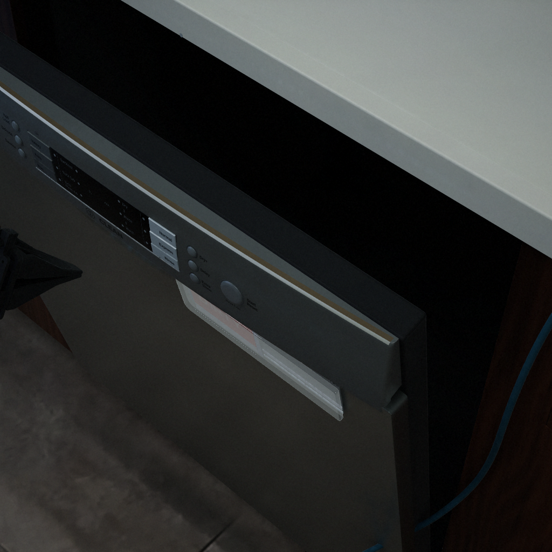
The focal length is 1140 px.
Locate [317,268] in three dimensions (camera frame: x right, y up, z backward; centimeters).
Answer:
(3.1, 0.5, -84.0)

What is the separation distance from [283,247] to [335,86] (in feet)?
0.454

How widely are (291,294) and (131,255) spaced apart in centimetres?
24.9

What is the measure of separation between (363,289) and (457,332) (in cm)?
88.0

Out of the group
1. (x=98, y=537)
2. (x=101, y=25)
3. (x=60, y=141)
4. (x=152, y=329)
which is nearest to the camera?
(x=60, y=141)

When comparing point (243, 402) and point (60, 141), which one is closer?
point (60, 141)

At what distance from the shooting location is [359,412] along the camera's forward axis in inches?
35.49

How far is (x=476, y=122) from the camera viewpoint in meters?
0.865

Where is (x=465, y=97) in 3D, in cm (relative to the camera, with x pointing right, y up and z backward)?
(14.7, 13.9, -88.4)

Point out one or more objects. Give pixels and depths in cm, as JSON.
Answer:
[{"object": "blue cable", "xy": [491, 455], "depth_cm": 99.9}]

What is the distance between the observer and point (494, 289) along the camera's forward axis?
1734 mm

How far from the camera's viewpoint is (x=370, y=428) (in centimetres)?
91.3

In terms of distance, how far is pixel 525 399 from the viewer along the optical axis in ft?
3.124

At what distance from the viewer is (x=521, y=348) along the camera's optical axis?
3.010 feet

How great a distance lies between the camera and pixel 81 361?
1.604 m

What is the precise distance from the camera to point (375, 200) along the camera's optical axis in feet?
6.088

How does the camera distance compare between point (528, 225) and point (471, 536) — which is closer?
point (528, 225)

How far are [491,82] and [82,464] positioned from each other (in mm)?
974
